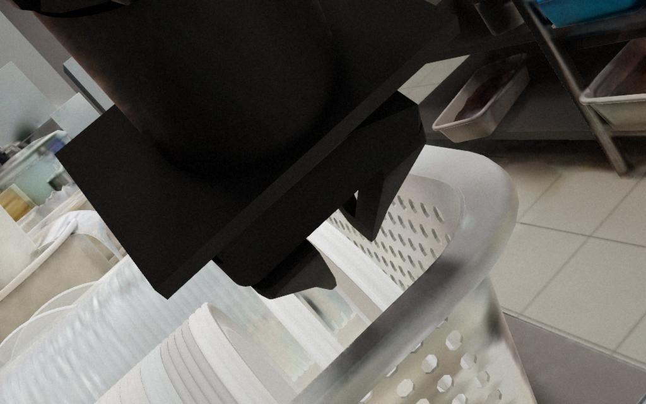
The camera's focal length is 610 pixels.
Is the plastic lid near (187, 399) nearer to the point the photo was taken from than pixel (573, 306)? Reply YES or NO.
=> YES
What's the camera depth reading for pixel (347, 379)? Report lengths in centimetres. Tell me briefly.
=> It's 17.8 cm away.
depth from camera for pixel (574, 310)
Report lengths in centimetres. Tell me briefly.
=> 150.8 cm from the camera.
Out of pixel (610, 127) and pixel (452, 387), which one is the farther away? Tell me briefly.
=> The more distant is pixel (610, 127).
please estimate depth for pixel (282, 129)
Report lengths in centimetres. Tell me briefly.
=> 14.6 cm.
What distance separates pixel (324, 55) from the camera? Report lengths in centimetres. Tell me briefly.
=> 14.9 cm.
